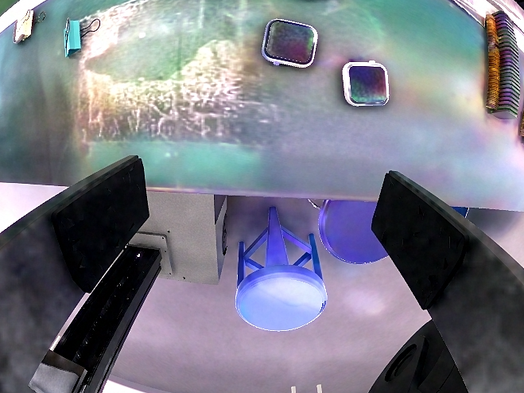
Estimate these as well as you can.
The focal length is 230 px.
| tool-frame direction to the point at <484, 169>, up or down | Down. |
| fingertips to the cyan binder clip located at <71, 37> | 30.4 cm. |
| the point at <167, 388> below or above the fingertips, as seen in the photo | Below. |
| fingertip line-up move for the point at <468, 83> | 27.0 cm right / 9.1 cm up. |
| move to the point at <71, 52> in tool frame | 23.7 cm left / 12.2 cm up / 16.1 cm forward. |
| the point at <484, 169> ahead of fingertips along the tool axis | 16.2 cm. |
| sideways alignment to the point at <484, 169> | 33.9 cm right. |
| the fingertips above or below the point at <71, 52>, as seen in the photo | Below. |
